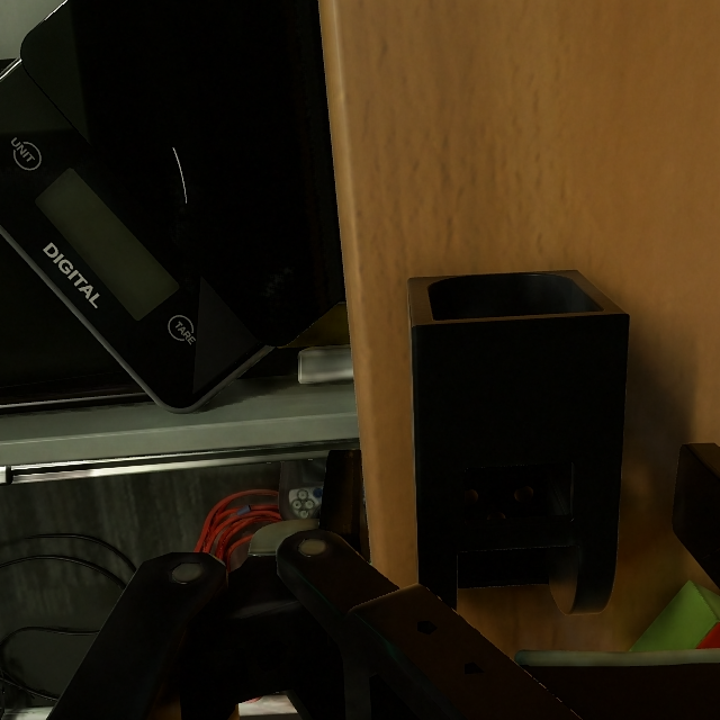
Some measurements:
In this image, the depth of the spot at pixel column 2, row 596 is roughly 52 in.
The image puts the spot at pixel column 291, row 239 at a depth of 12 in.
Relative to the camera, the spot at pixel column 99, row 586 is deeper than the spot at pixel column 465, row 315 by 44 in.
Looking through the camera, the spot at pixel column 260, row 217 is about 12 in away.
